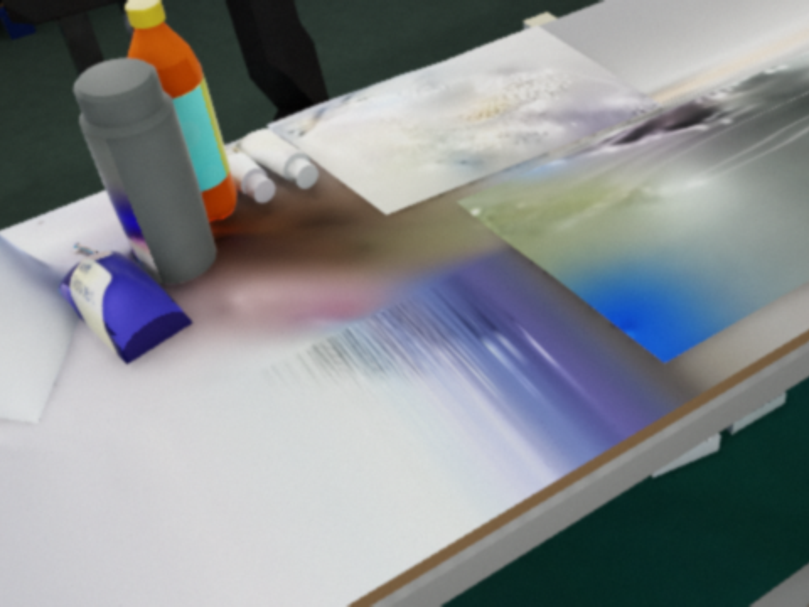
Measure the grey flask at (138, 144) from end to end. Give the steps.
Actual size ≈ 21.0 cm
Opposite edges: (105, 61), (191, 279)
Size in the image = √((191 - 105)² + (279 - 61)²) = 234 px
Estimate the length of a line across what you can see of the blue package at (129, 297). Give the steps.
Actual size ≈ 7.1 cm
Opposite edges: (94, 333), (151, 276)
Size in the image = √((151 - 94)² + (333 - 276)²) = 81 px
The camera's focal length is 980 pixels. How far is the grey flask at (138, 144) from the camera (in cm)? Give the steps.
Depth = focal length · actual size / size in the image = 980 · 21.0 / 234 = 87.9 cm
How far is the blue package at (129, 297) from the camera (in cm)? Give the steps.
Depth = focal length · actual size / size in the image = 980 · 7.1 / 81 = 85.9 cm
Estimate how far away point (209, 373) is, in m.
0.847
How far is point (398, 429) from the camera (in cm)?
79.1
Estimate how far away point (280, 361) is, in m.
0.853
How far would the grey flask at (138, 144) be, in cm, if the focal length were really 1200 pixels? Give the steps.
Depth = focal length · actual size / size in the image = 1200 · 21.0 / 234 = 107.7 cm
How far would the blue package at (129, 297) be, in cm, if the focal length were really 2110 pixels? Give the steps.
Depth = focal length · actual size / size in the image = 2110 · 7.1 / 81 = 185.0 cm
